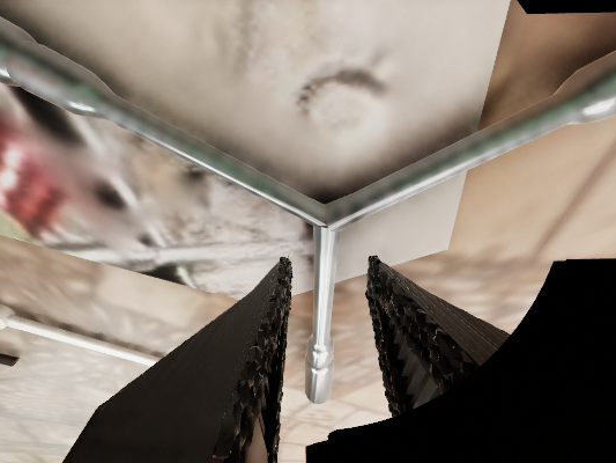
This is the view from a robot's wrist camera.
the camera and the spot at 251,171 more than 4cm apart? yes
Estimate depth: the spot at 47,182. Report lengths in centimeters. 10.5
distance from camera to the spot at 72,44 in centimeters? 7.8
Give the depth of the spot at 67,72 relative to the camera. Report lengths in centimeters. 7.1
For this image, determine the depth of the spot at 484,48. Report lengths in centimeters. 7.8
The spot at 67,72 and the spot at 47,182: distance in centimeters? 6.1
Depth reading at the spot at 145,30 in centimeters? 7.6
